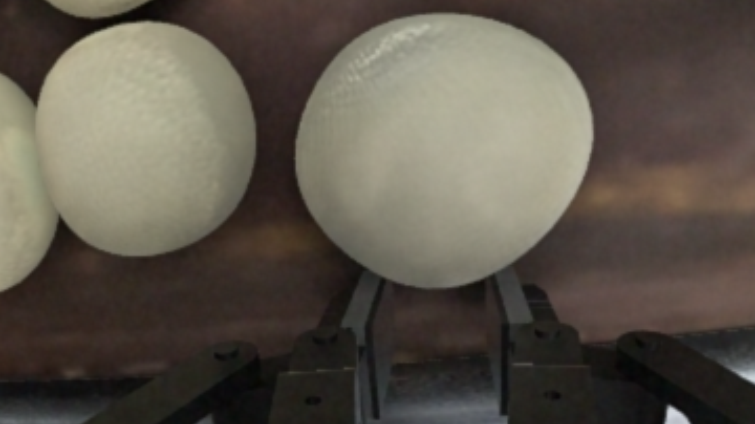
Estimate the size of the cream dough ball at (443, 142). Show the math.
Actual size ≈ 6.1 cm
Edge pixels: (378, 274), (503, 23)
Size in pixels = √((503 - 378)² + (274 - 23)²) = 280 px
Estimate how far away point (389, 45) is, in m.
0.113
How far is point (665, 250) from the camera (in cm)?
16.2
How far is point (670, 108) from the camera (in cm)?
15.0
